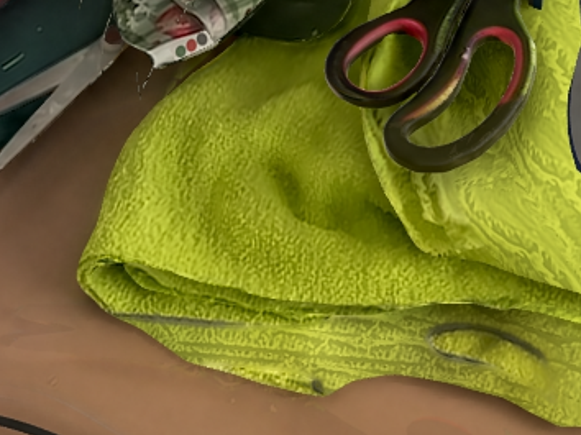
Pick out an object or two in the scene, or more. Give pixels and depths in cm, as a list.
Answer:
- scissors (92, 64): 88.5 cm

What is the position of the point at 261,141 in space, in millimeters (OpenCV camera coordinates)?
(-13, -33, 833)

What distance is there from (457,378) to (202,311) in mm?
115

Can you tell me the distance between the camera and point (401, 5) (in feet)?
2.731

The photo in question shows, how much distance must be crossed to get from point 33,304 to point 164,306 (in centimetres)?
6.0

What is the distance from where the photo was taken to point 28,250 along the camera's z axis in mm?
854

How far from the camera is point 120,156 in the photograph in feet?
2.772

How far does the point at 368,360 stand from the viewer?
0.804 m

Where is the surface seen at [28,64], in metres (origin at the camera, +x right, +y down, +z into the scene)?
(-0.123, -0.072, 0.894)

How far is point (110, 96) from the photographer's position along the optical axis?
35.36 inches

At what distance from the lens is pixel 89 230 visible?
857mm

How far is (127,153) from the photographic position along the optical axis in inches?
33.27

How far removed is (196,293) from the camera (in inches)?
32.24
